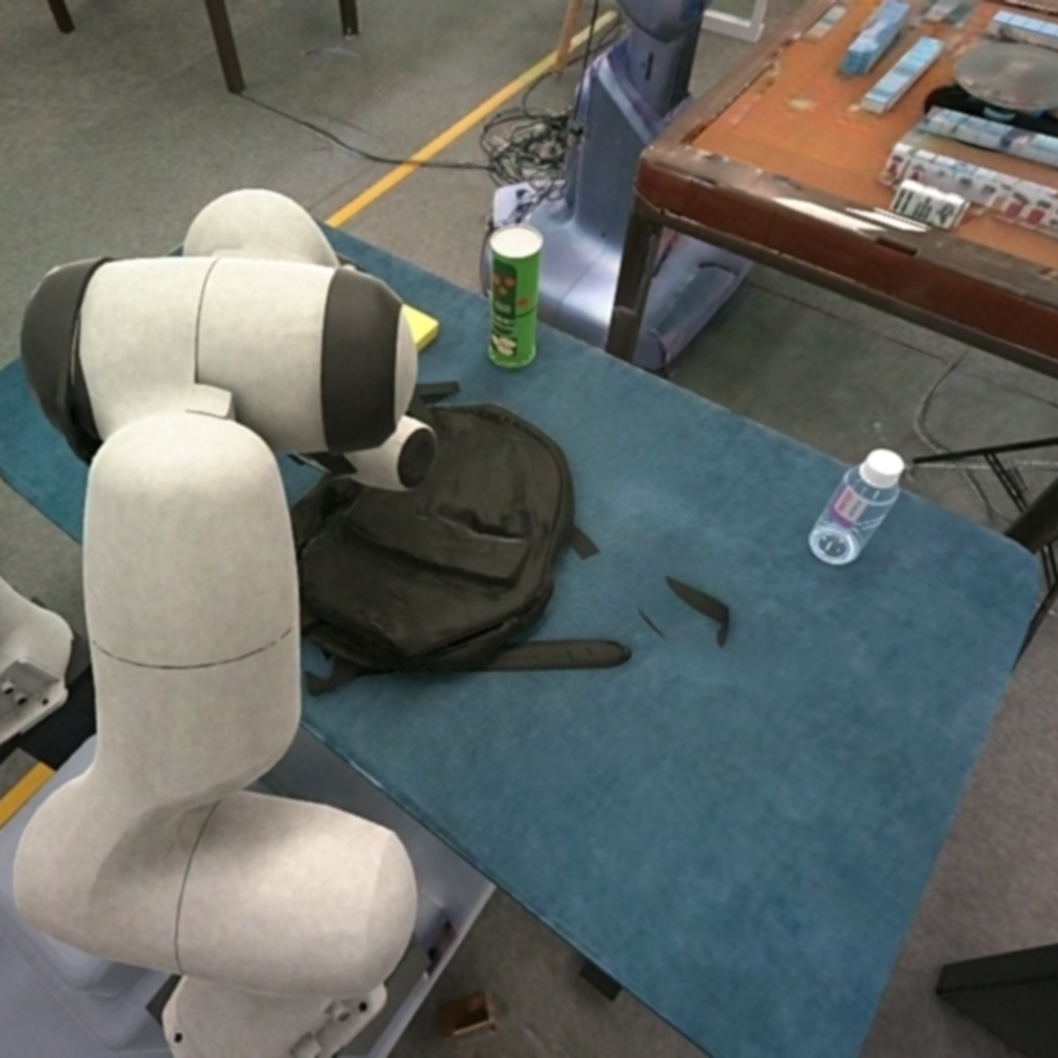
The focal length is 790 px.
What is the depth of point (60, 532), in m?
2.048
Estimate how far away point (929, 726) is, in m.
0.866
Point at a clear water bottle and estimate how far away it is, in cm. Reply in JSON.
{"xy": [855, 515], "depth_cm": 89.9}
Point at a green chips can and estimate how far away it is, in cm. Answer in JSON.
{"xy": [517, 269], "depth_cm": 105.8}
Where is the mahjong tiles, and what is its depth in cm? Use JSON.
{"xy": [911, 166], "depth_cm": 137.4}
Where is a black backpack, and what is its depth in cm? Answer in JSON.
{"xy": [448, 559], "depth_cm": 96.4}
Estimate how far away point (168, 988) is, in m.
0.762
